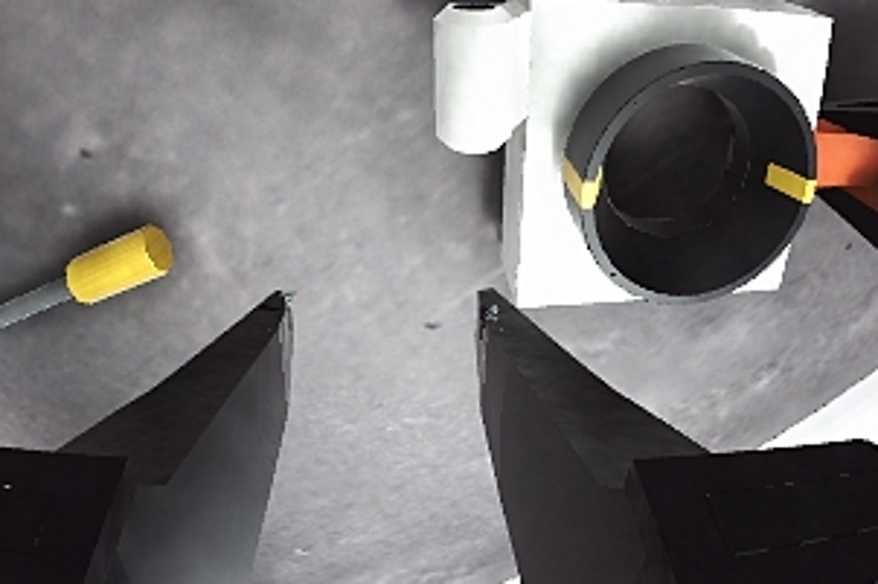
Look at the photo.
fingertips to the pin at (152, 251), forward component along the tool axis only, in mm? 65mm
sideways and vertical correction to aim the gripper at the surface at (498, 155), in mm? Right by 32mm, then up by 1mm
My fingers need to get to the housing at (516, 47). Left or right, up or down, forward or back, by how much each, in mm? Right by 28mm, then up by 41mm, then forward by 40mm
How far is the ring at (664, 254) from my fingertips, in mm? 84mm
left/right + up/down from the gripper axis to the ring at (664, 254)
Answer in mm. Right by 71mm, then down by 11mm
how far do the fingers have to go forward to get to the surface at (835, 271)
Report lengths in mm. 83mm
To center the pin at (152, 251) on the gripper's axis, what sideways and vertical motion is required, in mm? Left by 68mm, then down by 20mm
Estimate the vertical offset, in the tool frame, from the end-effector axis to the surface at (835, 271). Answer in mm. Down by 43mm
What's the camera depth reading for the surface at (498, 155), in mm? 194mm
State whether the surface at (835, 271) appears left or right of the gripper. Right
